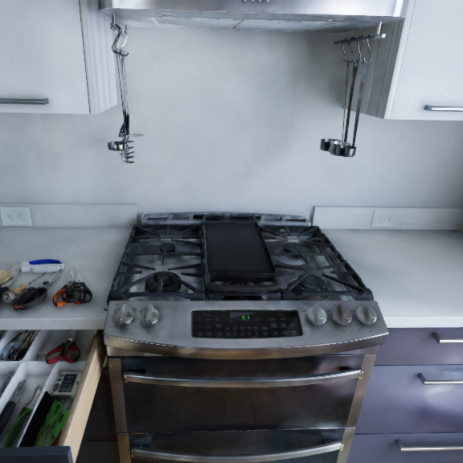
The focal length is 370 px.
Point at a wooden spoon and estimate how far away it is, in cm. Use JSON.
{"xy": [5, 276], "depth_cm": 118.0}
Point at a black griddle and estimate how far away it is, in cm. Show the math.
Position in the image: (224, 244)
Edges: (204, 254), (268, 251)
Size in pixels = √((268 - 204)² + (254 - 251)²) = 64 px
Real size ≈ 21.8 cm
Depth = focal length · real size / size in pixels = 370 · 21.8 / 64 = 126.0 cm
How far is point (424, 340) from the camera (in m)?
1.126
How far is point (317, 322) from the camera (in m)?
0.991
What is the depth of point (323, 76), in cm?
139.1
